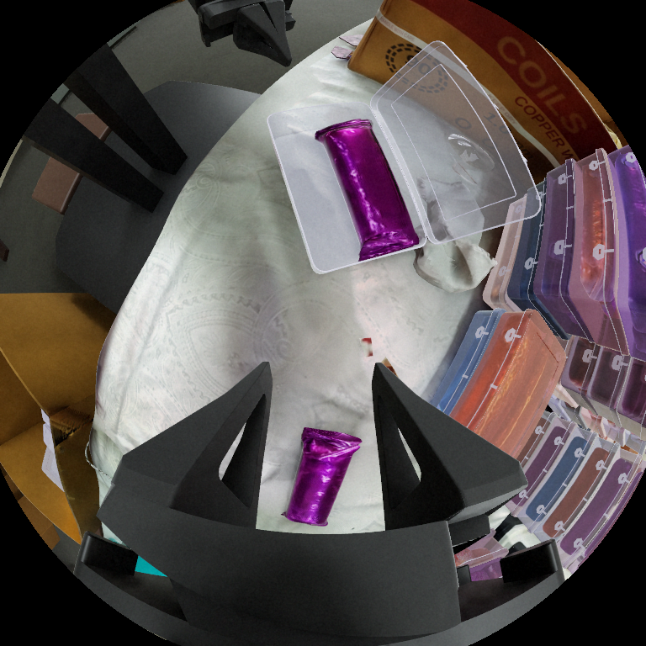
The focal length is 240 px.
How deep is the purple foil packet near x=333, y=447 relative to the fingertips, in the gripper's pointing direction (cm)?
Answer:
3.5 cm
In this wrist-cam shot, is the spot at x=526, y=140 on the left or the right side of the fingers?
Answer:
Right
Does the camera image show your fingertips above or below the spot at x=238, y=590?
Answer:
Above
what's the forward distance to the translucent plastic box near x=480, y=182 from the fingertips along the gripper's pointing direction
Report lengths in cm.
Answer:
8.3 cm
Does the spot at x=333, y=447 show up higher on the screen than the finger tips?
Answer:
No
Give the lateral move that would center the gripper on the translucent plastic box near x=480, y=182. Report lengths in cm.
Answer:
Right 11.2 cm
